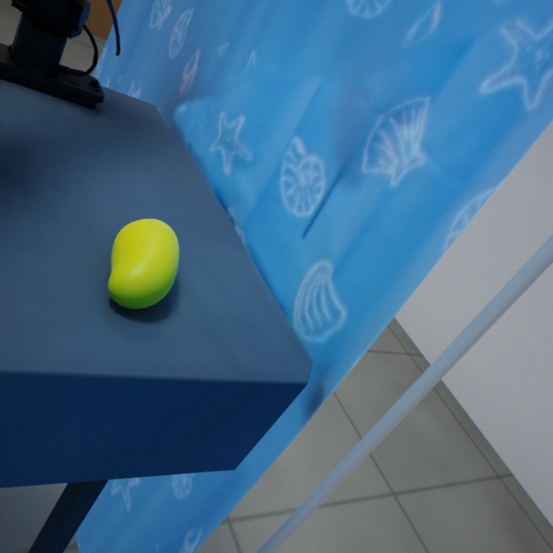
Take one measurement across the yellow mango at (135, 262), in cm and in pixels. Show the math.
True span ~ 6.2 cm
Endpoints: (110, 260), (177, 267)
Apparent span = sqrt((177 - 110)**2 + (267 - 260)**2) = 67 px
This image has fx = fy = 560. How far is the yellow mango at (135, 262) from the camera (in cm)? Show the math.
Distance = focal length * true span / apparent span = 560 * 6.2 / 67 = 51.8 cm
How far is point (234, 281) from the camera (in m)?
0.67
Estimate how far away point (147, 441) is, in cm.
54.5
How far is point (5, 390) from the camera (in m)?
0.42
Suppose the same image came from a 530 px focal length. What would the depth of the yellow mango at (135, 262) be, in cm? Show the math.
Distance = focal length * true span / apparent span = 530 * 6.2 / 67 = 49.0 cm
